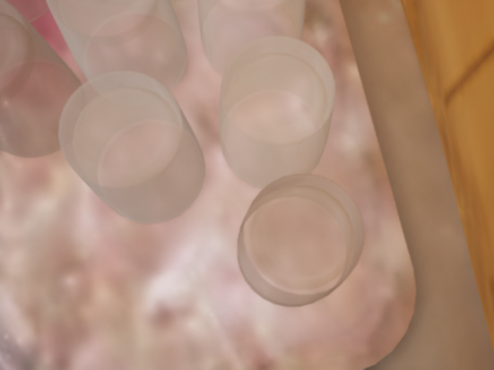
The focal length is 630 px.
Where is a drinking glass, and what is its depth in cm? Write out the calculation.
Location: (296, 219)
Endpoints: (246, 214), (354, 267)
Apparent size = √((354 − 246)² + (267 − 214)²) = 120 px
True size ≈ 4.9 cm
Distance from the camera = focal length × true size ÷ apparent size = 630 × 4.9 ÷ 120 = 25.7 cm
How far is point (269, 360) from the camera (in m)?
0.326
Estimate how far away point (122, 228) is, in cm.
34.2
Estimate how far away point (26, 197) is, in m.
0.343
